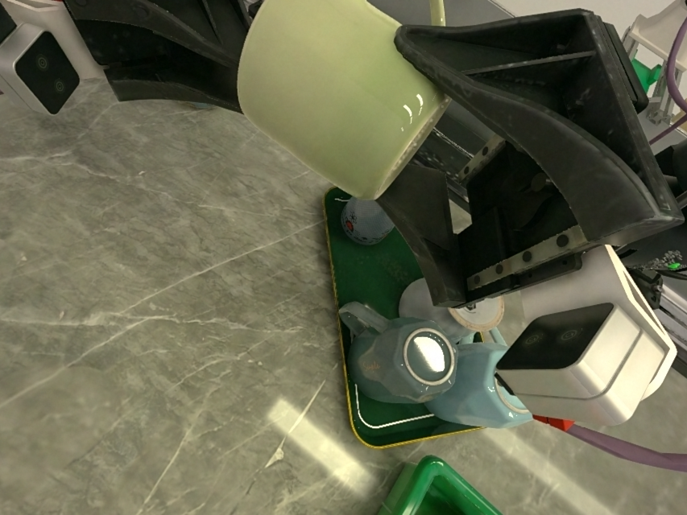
The depth of point x=88, y=492 is 26.0 centimetres.
The depth of the dark grey blue mug at x=423, y=368 is 26.2 centimetres.
The depth of point x=432, y=367 is 26.5 centimetres.
The depth of point x=167, y=501 is 27.3 centimetres.
The depth of the green mug at x=326, y=114 is 14.3 centimetres.
The depth of point x=424, y=434 is 33.5 centimetres.
Along the camera's viewing axis, point x=2, y=367 is 27.4 centimetres out.
Point x=595, y=117 appears at a camera distance of 12.4 centimetres.
